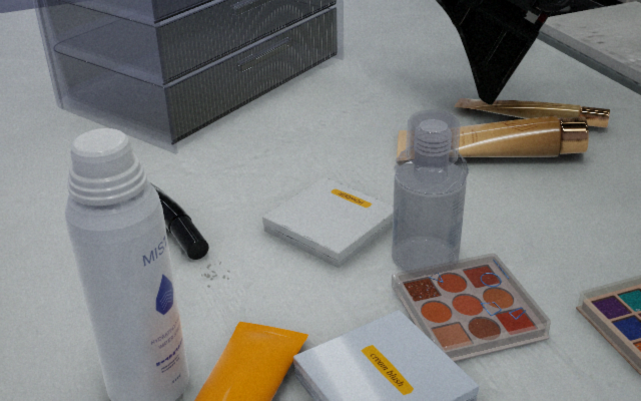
Q: Less than 300 mm between the lens and the eyeshadow palette at column 455, row 309? (yes/no)
A: No.
Q: Less than 800 mm between the lens and the white flat box at column 347, row 222? (yes/no)
A: Yes.
Q: Less than 2000 mm between the lens and the point at column 593, row 30? (yes/no)
A: Yes.
